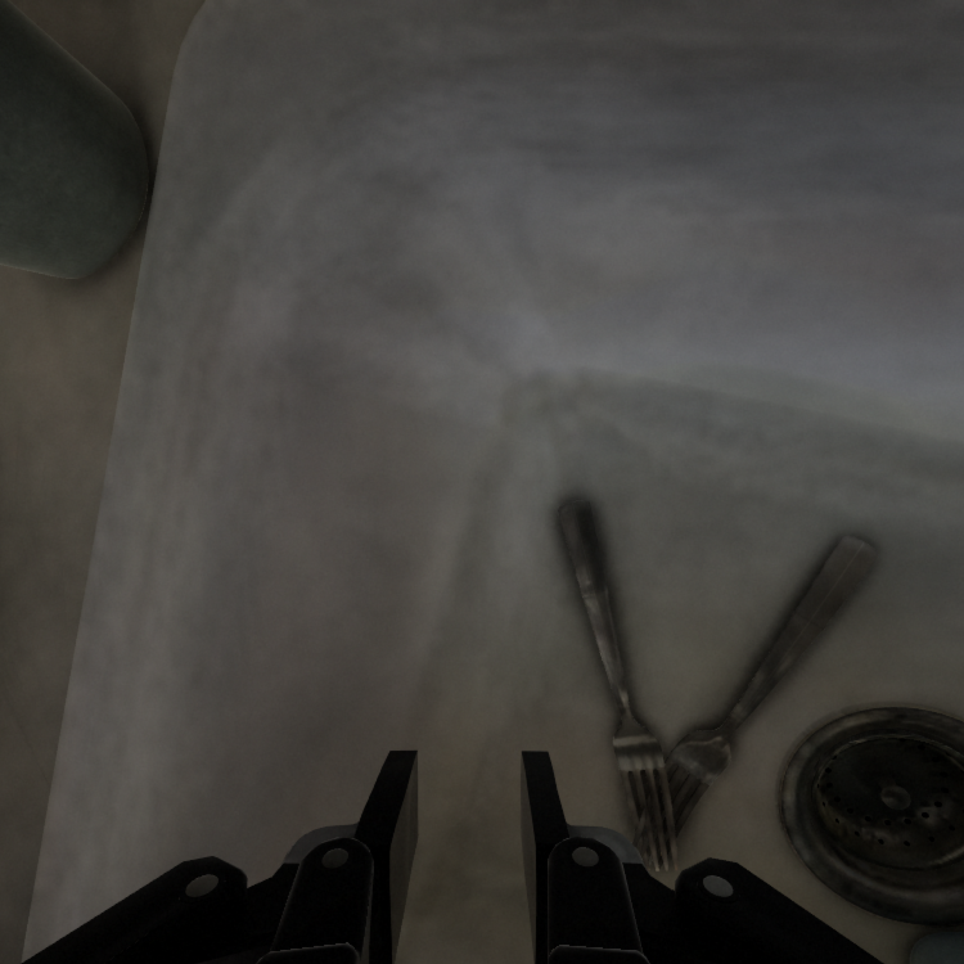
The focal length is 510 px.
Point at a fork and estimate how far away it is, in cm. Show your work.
Position in the image: (635, 743)
Edges: (574, 501), (668, 869)
Span in the image = √((668 - 574)² + (869 - 501)²) = 380 px
Actual span ≈ 20.3 cm
Depth = focal length · actual span / span in the image = 510 · 20.3 / 380 = 27.2 cm
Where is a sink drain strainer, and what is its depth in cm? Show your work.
Position in the image: (877, 776)
Edges: (882, 866), (925, 737)
Span in the image = √((925 - 882)² + (866 - 737)²) = 136 px
Actual span ≈ 7.3 cm
Depth = focal length · actual span / span in the image = 510 · 7.3 / 136 = 27.4 cm
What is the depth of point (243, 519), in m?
0.142
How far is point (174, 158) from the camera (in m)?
0.124
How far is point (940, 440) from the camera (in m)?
0.216
